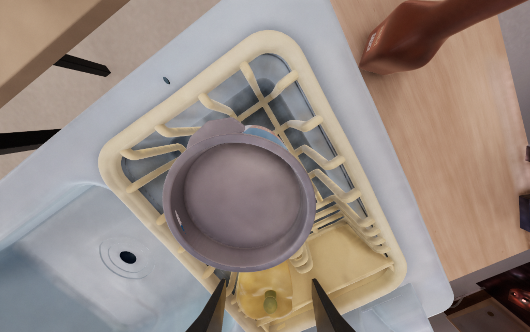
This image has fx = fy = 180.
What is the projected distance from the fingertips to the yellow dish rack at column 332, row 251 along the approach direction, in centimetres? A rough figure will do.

Roughly 3 cm

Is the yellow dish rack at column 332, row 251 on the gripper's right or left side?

Right

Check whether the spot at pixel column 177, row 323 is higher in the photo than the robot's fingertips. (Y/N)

N

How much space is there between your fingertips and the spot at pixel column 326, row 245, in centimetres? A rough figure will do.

Roughly 6 cm

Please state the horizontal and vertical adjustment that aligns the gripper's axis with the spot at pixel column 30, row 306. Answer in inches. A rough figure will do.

Left: 10 in, down: 3 in

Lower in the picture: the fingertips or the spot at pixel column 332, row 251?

The fingertips

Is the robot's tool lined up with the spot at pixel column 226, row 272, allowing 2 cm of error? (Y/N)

N

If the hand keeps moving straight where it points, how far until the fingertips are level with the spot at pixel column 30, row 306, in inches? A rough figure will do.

Roughly 2 in

